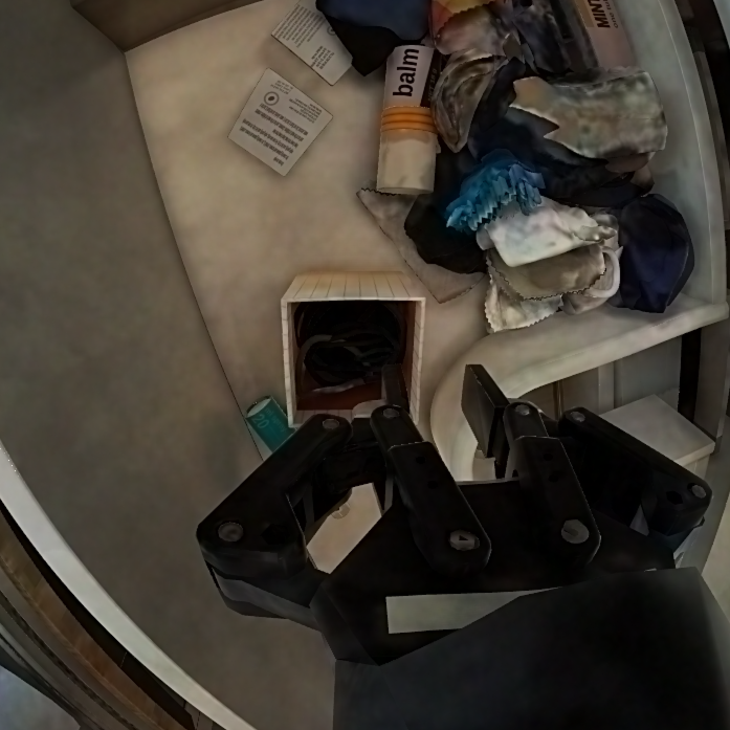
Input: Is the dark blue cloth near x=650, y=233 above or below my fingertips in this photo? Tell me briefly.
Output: The dark blue cloth near x=650, y=233 appears above the fingertips in the photo.
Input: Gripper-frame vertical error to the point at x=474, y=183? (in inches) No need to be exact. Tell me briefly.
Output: The gripper should go 3 inches up.
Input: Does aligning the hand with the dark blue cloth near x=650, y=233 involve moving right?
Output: yes
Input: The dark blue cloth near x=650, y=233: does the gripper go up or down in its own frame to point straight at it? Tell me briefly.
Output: It's up.
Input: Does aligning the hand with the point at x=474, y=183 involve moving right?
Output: yes
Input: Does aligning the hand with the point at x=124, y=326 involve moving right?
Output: no
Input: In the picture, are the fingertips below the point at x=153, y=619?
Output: No.
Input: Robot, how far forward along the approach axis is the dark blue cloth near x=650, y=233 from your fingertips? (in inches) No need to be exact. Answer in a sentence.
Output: Counting only the direction the gripper points, the dark blue cloth near x=650, y=233 is ahead of the jaw tips by 2 inches.
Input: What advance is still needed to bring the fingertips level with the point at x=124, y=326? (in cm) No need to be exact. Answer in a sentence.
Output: Depth-wise, along the approach, the point at x=124, y=326 lies in front of the fingers by 1 centimeter.
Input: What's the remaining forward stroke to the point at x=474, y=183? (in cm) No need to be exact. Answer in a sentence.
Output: The forward distance from the fingertips along the tool axis to the point at x=474, y=183 is 5 centimeters.
